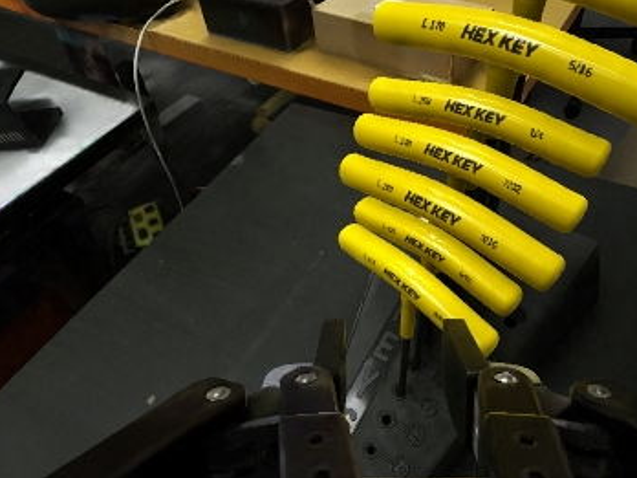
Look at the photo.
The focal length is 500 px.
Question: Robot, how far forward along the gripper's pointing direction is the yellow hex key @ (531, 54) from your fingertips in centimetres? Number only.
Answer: 4.9

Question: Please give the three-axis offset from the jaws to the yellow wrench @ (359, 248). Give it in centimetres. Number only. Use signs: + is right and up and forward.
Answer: (-1.1, 1.9, 5.4)

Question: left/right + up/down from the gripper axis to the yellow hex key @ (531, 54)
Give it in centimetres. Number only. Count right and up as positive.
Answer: (5.5, 9.6)

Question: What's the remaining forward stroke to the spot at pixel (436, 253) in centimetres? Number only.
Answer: 4.0

